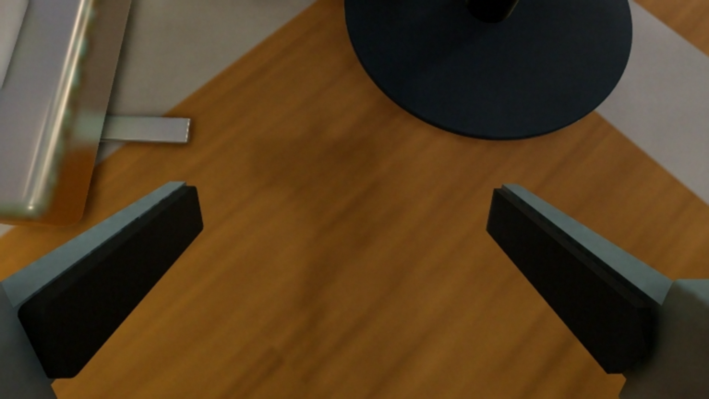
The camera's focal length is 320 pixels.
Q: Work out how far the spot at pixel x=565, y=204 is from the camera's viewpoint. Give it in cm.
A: Around 47.1 cm
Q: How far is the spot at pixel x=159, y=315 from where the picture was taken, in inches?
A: Around 16.7 in
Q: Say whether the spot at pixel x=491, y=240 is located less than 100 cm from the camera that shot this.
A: Yes
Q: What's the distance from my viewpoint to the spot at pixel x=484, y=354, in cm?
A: Around 42.1 cm
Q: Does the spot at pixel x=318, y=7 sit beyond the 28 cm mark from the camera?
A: Yes
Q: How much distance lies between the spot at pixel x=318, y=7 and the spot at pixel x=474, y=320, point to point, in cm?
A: Around 54.1 cm
